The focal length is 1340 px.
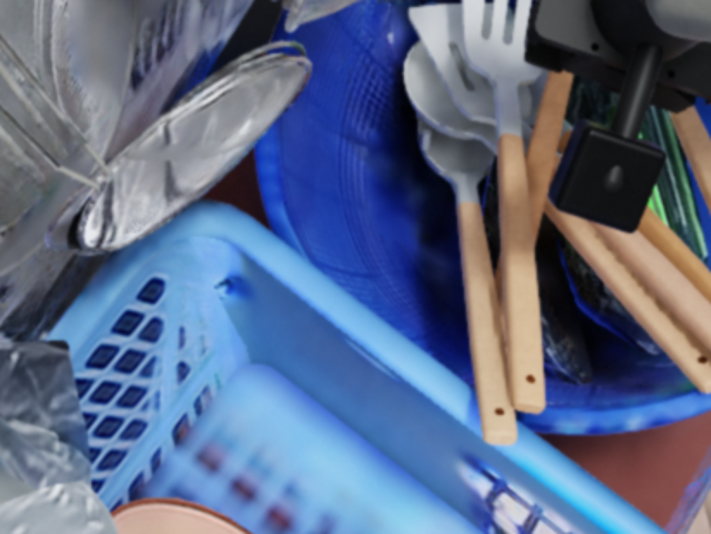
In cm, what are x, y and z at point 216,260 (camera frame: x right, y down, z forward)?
(-7.5, -0.4, 72.3)

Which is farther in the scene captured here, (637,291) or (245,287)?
(245,287)

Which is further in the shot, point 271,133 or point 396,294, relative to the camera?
point 396,294

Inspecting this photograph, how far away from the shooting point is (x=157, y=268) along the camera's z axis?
71.8 cm

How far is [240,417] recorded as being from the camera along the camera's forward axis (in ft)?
2.708

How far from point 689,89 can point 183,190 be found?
0.251 m

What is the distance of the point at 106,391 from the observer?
75.0 cm

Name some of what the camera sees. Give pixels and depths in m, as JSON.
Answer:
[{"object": "hanging strainer", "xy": [137, 211], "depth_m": 0.533}, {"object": "spoon", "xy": [463, 159], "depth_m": 0.822}]

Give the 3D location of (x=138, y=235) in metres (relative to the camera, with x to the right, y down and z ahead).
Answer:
(-0.093, -0.013, 0.576)

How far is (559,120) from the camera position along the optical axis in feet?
2.411

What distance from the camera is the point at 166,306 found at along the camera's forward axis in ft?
2.446

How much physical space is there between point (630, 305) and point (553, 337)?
8.6 centimetres

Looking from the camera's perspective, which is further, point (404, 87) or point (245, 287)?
point (404, 87)

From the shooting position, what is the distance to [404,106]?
843 millimetres

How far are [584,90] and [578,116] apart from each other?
0.057 feet

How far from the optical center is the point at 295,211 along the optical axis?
0.717 metres

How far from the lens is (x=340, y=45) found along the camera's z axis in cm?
78.5

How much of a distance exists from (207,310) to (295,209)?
0.305 ft
